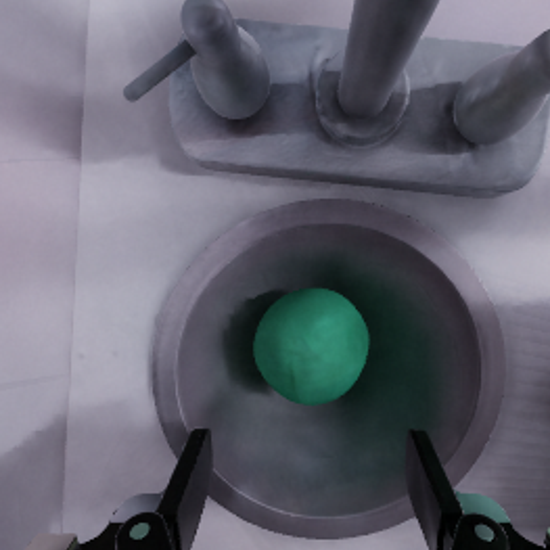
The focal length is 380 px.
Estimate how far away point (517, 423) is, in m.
0.183
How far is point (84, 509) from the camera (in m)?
0.193
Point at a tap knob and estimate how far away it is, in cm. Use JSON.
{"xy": [502, 88], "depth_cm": 12.3}
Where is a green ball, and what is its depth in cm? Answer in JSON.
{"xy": [325, 337], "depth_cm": 18.4}
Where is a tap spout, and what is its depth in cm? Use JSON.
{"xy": [387, 49], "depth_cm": 9.8}
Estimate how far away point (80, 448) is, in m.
0.190
